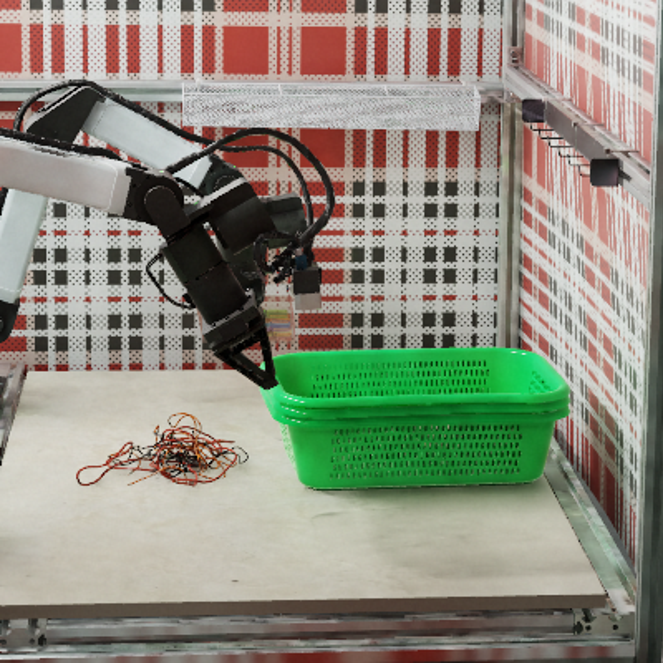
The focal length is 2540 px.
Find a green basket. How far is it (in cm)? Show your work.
Location: (310, 453)
Edge pixels: (282, 438), (548, 454)
Size in pixels = √((548 - 282)² + (454 - 438)²) = 266 px
Actual size ≈ 33.5 cm
Depth = focal length · actual size / size in pixels = 2540 · 33.5 / 266 = 319.9 cm
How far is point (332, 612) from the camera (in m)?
2.75
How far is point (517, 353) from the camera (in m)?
3.38
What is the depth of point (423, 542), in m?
2.96
